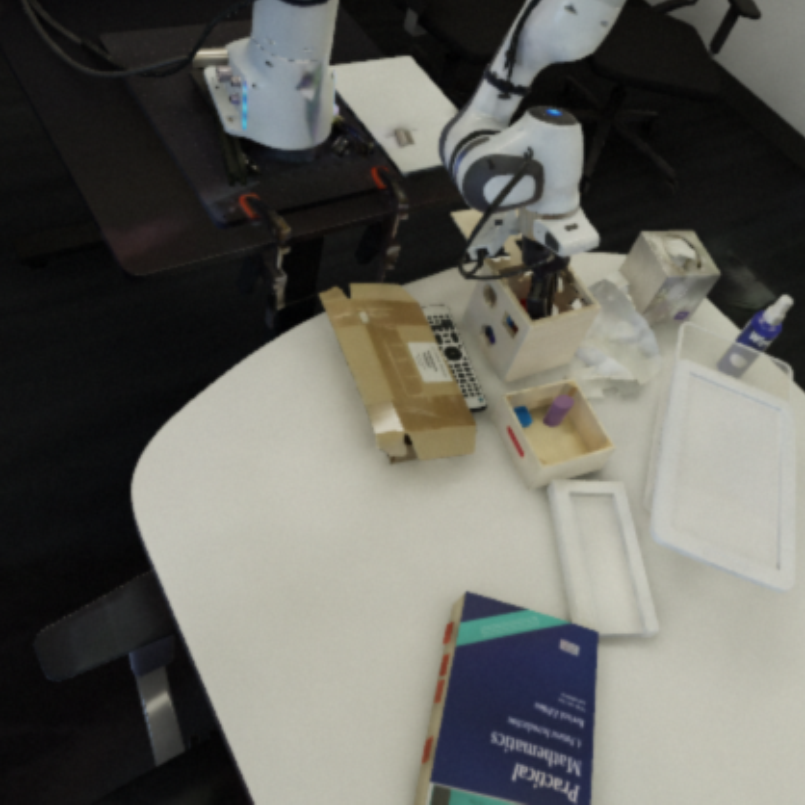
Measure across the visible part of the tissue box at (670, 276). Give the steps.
Actual span ≈ 15.5 cm
Opposite edges: (632, 249), (702, 299)
Span in pixels = √((702 − 632)² + (299 − 249)²) = 86 px
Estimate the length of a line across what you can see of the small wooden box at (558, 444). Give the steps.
Actual span ≈ 14.9 cm
Opposite edges: (530, 387), (575, 477)
Span in pixels = √((575 − 530)² + (477 − 387)²) = 101 px
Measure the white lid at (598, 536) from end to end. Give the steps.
Actual span ≈ 21.9 cm
Opposite edges: (588, 481), (617, 637)
Span in pixels = √((617 − 588)² + (637 − 481)²) = 159 px
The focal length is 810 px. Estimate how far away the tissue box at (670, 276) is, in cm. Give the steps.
Depth = focal length × actual span ÷ span in pixels = 810 × 15.5 ÷ 86 = 146.0 cm
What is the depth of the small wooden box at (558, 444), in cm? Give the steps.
Depth = focal length × actual span ÷ span in pixels = 810 × 14.9 ÷ 101 = 119.5 cm
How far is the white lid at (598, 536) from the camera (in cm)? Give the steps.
Depth = focal length × actual span ÷ span in pixels = 810 × 21.9 ÷ 159 = 111.6 cm
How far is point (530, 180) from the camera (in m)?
1.075
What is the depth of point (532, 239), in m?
1.162
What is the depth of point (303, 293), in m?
1.434
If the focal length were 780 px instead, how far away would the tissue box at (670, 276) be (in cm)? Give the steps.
Depth = focal length × actual span ÷ span in pixels = 780 × 15.5 ÷ 86 = 140.6 cm
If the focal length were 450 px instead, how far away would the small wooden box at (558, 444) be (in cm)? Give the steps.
Depth = focal length × actual span ÷ span in pixels = 450 × 14.9 ÷ 101 = 66.4 cm
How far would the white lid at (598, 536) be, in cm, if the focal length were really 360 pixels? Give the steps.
Depth = focal length × actual span ÷ span in pixels = 360 × 21.9 ÷ 159 = 49.6 cm
